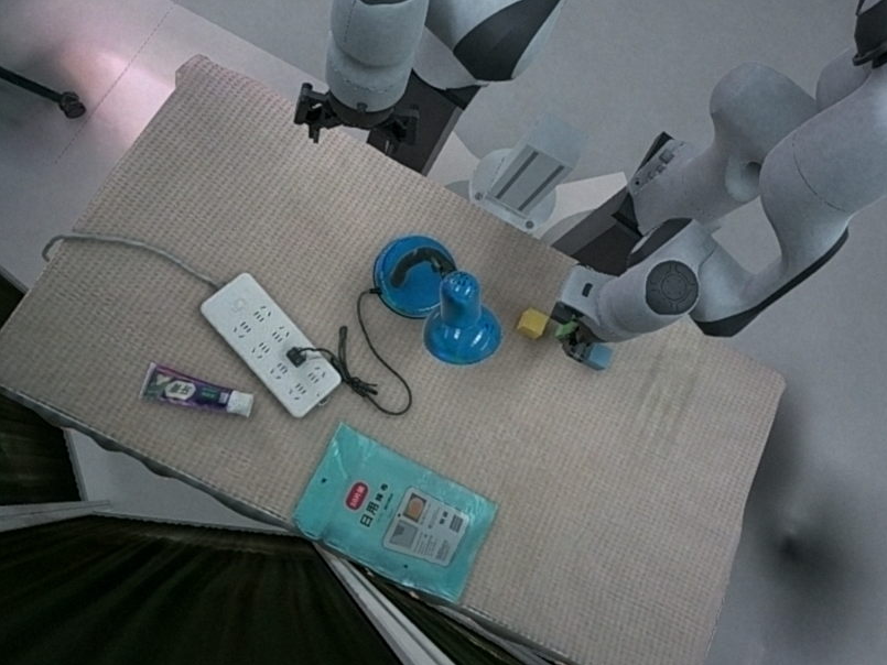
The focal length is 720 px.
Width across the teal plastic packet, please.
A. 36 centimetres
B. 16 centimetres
B.
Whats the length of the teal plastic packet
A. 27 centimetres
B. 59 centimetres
A.
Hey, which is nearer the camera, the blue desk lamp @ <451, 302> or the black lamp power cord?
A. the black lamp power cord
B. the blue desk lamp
B.
